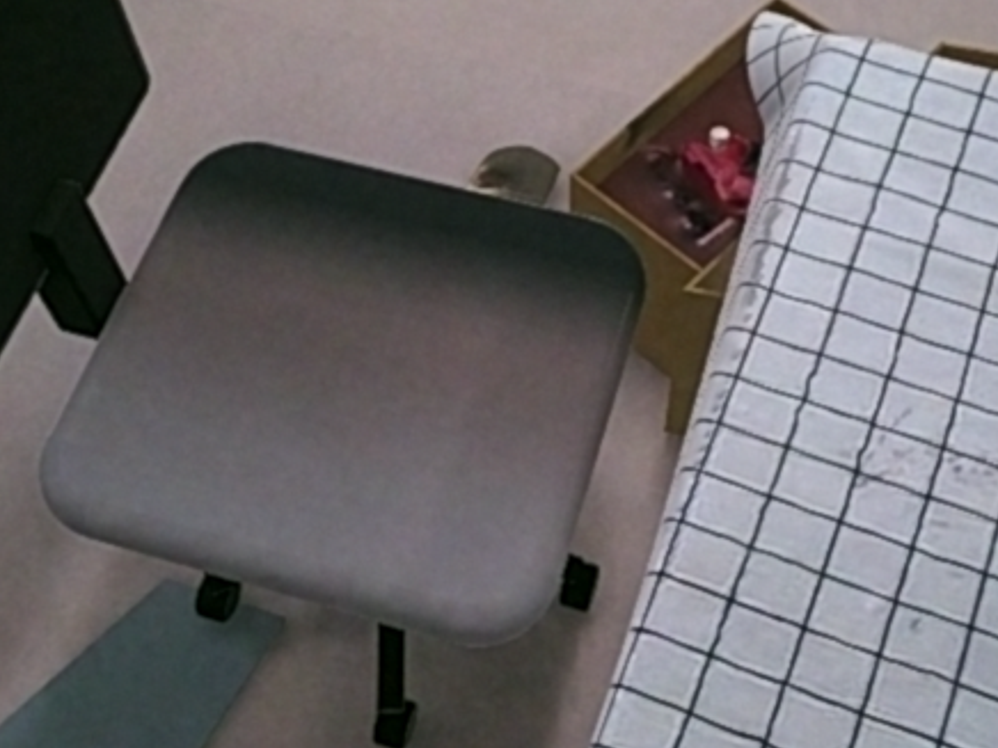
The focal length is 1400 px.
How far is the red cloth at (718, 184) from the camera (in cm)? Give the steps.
Actual span ≈ 8.0 cm
Endpoints: (714, 146), (723, 217)
Span in the image = √((723 - 714)² + (217 - 146)²) = 72 px
Distance = focal length · actual span / span in the image = 1400 · 8.0 / 72 = 155.6 cm
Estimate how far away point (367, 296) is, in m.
1.283
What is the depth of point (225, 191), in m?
1.346
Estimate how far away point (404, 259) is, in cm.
130.2
